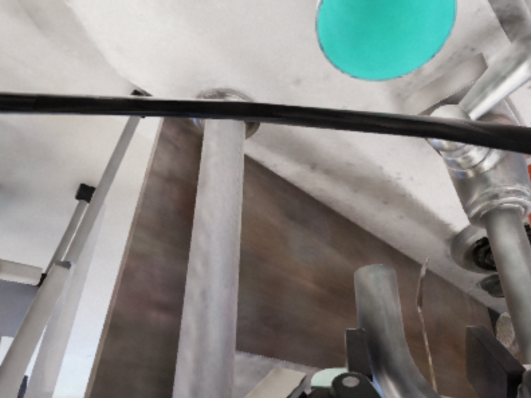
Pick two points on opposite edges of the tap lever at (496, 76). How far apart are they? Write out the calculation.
Real size ≈ 1.7 cm
Edge pixels: (488, 67), (511, 93)
Apparent size = √((511 − 488)² + (93 − 67)²) = 35 px
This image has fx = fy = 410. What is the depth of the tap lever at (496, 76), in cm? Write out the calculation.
Distance from the camera = focal length × real size / apparent size = 410 × 1.7 / 35 = 19.9 cm
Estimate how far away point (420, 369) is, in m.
0.376
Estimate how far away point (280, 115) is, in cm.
6.1
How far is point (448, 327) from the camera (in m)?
0.460
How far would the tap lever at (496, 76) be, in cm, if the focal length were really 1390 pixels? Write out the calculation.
Distance from the camera = focal length × real size / apparent size = 1390 × 1.7 / 35 = 67.5 cm
